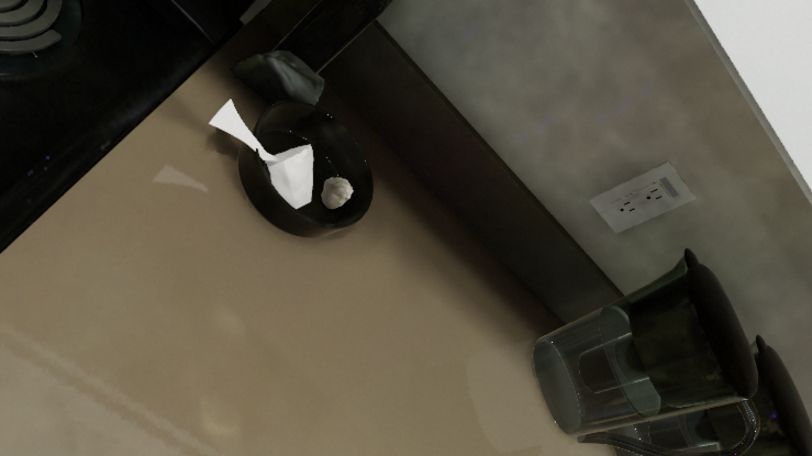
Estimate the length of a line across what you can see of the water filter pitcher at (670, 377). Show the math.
Physical span: about 26.4 cm
Edges: (574, 437), (744, 333)
Span in the image = sqrt((744 - 574)^2 + (437 - 333)^2) = 199 px
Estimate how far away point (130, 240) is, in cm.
53.0
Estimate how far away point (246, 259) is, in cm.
60.6
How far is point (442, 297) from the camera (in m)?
0.80
